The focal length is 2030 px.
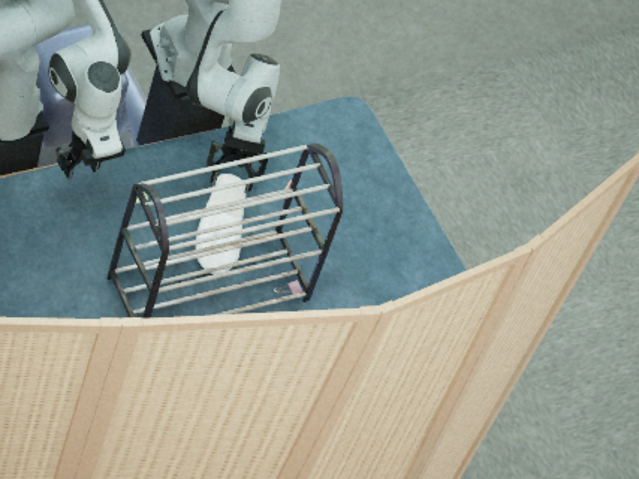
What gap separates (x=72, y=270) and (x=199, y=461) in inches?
32.55

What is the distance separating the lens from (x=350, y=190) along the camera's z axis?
4838mm

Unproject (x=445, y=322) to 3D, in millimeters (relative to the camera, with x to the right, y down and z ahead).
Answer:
(231, 153, 3742)

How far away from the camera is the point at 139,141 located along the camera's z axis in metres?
5.185

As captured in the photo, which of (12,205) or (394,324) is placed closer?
(394,324)

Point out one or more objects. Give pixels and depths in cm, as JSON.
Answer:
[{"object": "shoe rack", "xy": [153, 286], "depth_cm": 428.4}]

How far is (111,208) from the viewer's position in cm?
464.5

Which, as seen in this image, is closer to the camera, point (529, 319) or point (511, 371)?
point (529, 319)

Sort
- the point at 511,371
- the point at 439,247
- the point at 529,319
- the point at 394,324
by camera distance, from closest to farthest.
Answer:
the point at 394,324, the point at 529,319, the point at 511,371, the point at 439,247

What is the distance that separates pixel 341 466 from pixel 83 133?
889 mm

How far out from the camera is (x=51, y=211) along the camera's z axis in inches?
181.17

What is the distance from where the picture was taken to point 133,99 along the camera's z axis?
5269 mm

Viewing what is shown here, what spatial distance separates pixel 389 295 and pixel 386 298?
0.039 feet

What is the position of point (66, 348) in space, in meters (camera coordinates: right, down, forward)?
(-0.426, 0.183, 3.418)

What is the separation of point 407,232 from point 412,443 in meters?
0.732

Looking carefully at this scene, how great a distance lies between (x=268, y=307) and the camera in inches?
180.83

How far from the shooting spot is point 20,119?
4.641m

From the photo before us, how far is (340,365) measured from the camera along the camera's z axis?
142.84 inches
